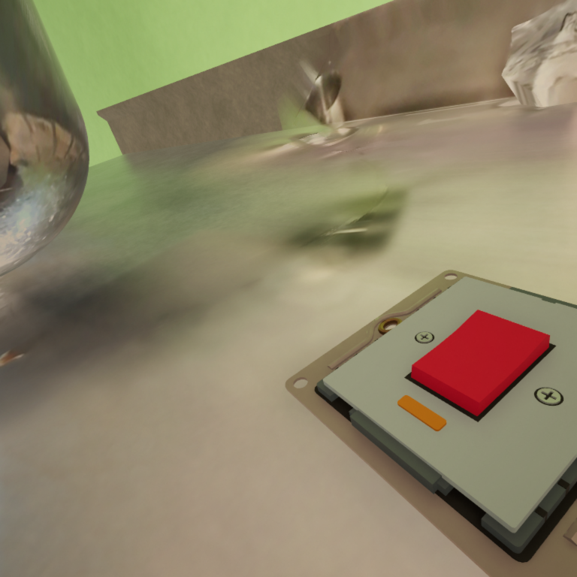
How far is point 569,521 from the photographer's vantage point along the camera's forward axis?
72 millimetres

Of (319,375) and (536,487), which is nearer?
(536,487)

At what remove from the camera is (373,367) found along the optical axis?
0.369 ft

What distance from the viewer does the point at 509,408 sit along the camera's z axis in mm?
90

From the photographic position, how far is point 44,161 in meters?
0.316

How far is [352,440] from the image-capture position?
0.323 ft

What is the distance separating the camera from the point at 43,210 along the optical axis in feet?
1.099

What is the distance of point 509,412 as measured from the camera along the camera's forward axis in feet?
0.292

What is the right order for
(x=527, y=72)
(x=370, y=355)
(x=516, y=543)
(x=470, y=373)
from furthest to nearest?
(x=527, y=72), (x=370, y=355), (x=470, y=373), (x=516, y=543)

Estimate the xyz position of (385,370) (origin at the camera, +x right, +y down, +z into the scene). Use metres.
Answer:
(0.028, 0.024, 0.110)

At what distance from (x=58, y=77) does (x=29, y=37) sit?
37mm

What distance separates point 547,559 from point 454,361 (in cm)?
4.4

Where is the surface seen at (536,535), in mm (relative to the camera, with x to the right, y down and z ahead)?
(46, 46, 71)

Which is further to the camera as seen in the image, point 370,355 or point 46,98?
point 46,98

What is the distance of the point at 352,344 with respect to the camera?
13.1 centimetres

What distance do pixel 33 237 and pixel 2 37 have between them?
15.4 centimetres

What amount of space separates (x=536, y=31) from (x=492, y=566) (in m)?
0.551
